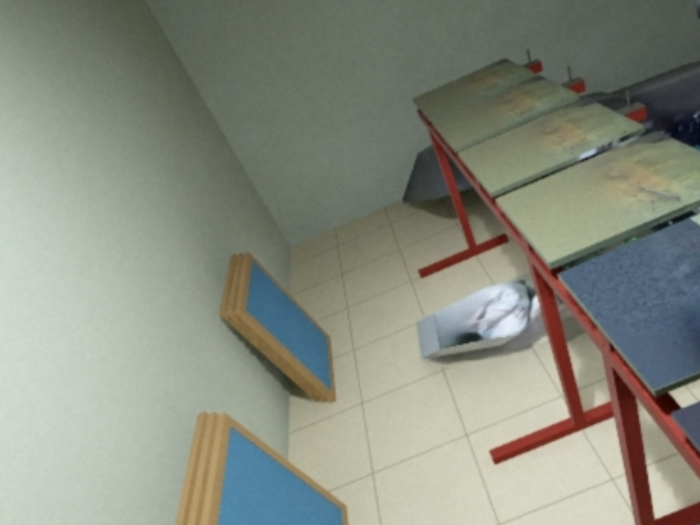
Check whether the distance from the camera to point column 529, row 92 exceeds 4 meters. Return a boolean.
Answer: false
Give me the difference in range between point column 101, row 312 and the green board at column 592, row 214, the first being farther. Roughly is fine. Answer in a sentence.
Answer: The camera's distance to point column 101, row 312 is greater than its distance to the green board at column 592, row 214 by 0.3 meters.
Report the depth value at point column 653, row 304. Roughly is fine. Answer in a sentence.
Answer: The z-distance from the camera to point column 653, row 304 is 1.0 meters.
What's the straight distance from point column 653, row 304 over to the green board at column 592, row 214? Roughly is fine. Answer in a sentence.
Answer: The direct distance between point column 653, row 304 and the green board at column 592, row 214 works out to 0.4 meters.
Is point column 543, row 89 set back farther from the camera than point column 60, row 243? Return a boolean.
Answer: true
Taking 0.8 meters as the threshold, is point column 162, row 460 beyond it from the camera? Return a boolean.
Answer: true
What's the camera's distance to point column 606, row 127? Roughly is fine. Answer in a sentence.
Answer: The distance from the camera to point column 606, row 127 is 1.6 meters.
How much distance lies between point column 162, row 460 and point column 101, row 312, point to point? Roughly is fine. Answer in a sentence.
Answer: The 3D distance between point column 162, row 460 and point column 101, row 312 comes to 0.4 meters.
